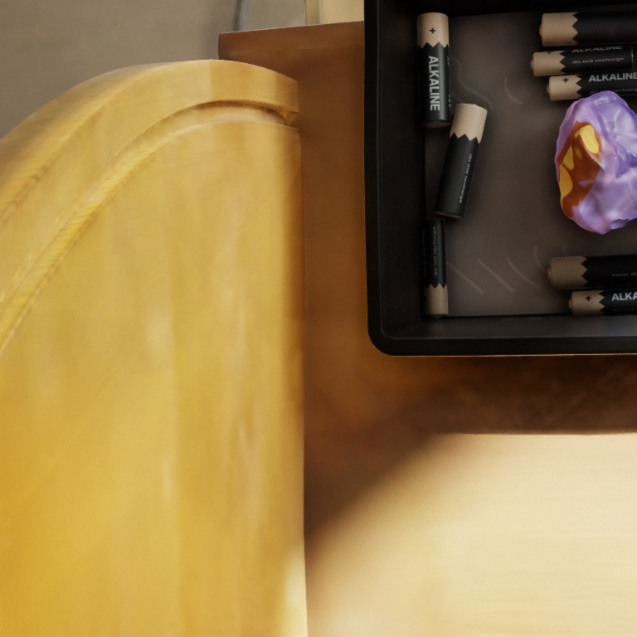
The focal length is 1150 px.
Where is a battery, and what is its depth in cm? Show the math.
Position in the image: (611, 274)
Endpoints: (606, 254), (608, 286)
Apparent size = sqrt((608 - 606)^2 + (286 - 254)^2) = 32 px
Real size ≈ 1.4 cm
Distance from the camera = focal length * real size / apparent size = 1150 * 1.4 / 32 = 50.3 cm
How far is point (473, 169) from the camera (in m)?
0.509
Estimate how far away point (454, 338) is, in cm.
47.0
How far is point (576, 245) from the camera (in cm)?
50.8
